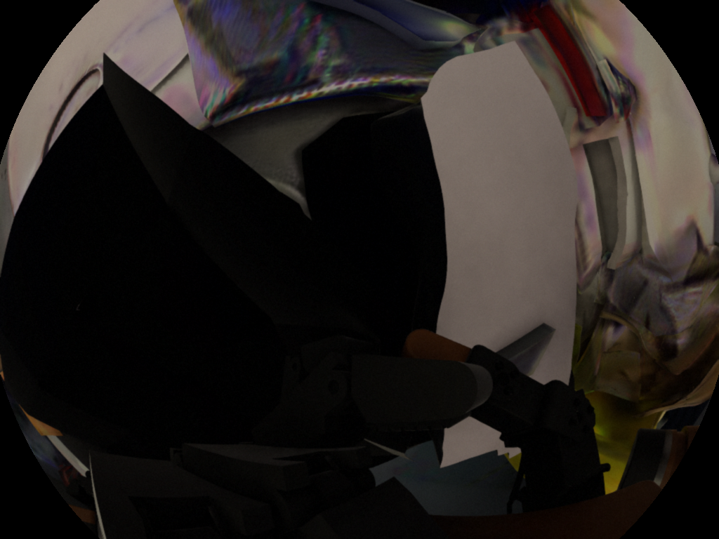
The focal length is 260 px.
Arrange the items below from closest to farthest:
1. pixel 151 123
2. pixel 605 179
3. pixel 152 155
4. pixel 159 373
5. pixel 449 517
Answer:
1. pixel 449 517
2. pixel 151 123
3. pixel 152 155
4. pixel 159 373
5. pixel 605 179

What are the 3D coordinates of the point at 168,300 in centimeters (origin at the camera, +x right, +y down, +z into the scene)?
(-15.8, 2.6, 17.3)

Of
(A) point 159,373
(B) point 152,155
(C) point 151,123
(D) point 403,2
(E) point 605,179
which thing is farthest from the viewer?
(E) point 605,179

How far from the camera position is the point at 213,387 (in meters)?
0.25

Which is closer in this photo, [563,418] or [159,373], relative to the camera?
[563,418]

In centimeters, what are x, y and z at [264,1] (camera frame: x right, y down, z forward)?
(-9.2, -26.0, 14.0)

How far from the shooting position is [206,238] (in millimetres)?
157

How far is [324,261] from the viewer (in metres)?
0.12

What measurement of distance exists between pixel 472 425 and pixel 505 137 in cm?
32.3

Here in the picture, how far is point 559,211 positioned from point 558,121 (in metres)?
0.09

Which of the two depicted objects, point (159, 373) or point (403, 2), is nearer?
point (403, 2)

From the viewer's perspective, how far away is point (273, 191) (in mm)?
95

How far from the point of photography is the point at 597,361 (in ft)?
1.14

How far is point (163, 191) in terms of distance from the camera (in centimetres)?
14.1

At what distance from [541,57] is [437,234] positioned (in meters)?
0.30

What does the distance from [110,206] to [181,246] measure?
7.3 cm

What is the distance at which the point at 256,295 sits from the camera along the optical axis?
0.616 feet

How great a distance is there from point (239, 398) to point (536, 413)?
0.28m

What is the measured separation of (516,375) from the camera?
8.8 cm

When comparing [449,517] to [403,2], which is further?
[403,2]

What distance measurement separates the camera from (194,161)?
0.10 metres

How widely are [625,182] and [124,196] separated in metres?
0.61

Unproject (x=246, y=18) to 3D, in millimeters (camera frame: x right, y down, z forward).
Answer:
(-109, -242, 146)
